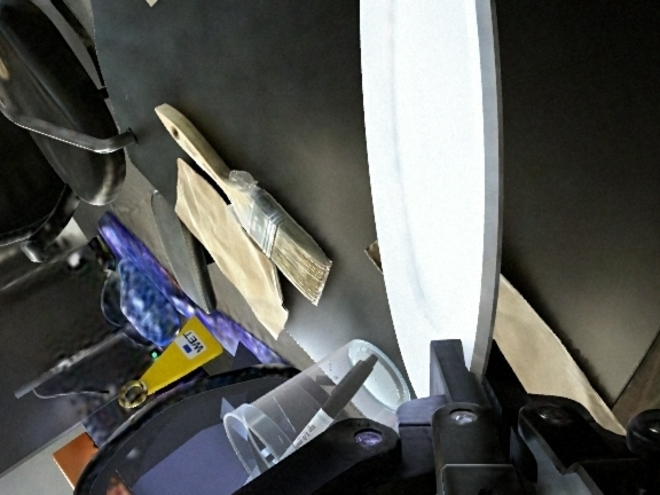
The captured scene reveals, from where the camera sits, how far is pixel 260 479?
0.109 meters

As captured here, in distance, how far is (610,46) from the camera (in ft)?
0.794

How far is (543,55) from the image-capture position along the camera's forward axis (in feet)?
0.870

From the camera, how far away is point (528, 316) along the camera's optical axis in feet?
1.133

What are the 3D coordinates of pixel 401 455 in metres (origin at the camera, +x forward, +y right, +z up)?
(0.120, 0.013, -0.037)

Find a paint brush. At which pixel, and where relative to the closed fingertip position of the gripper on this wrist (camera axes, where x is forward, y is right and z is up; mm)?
(261, 214), offset (330, -83, 56)

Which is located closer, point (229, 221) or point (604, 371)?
point (604, 371)

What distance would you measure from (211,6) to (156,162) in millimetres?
249

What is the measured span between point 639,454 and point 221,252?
0.538m

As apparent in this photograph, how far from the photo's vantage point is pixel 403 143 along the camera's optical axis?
0.270 m

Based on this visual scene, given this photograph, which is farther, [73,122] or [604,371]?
[73,122]

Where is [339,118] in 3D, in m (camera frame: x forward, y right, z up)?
(0.390, 0.006, 0.074)

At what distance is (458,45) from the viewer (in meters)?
0.169

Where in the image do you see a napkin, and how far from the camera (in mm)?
[254,285], 613 mm

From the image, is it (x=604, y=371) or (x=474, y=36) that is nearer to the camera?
(x=474, y=36)

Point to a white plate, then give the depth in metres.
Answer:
[410,49], 0.235 metres

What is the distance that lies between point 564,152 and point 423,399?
0.565 feet

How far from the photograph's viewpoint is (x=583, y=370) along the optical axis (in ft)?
1.114

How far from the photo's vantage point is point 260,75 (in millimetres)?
432

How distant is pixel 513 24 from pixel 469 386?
17.7 centimetres
